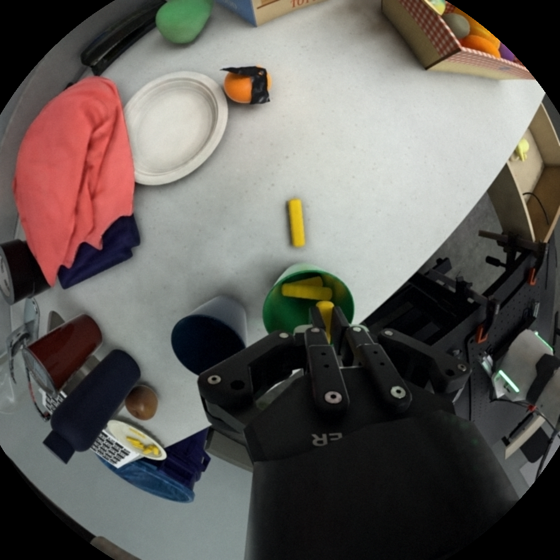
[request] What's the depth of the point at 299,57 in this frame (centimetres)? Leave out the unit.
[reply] 17.7
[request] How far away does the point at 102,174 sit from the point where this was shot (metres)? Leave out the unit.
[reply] 0.193
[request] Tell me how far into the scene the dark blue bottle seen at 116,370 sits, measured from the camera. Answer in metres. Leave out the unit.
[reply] 0.268
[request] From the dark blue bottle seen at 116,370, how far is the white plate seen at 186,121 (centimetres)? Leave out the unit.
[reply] 36.9
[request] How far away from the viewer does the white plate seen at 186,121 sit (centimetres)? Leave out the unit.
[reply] 20.5
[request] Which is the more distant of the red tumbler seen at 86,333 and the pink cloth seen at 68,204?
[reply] red tumbler
